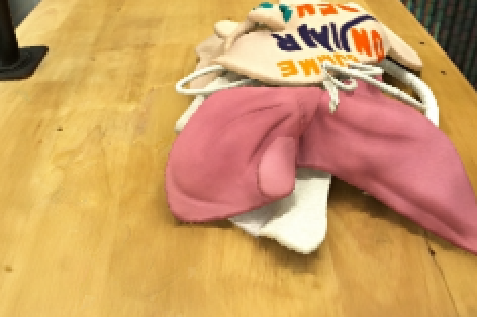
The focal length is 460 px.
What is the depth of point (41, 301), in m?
0.248
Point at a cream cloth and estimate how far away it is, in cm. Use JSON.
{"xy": [281, 29], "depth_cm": 41.5}
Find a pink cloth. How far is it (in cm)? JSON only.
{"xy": [249, 130], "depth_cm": 31.2}
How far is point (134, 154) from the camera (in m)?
0.369
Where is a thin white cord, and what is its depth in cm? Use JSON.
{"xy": [366, 69], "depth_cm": 36.8}
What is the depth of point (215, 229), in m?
0.314
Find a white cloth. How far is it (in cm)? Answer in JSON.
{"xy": [296, 233], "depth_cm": 28.6}
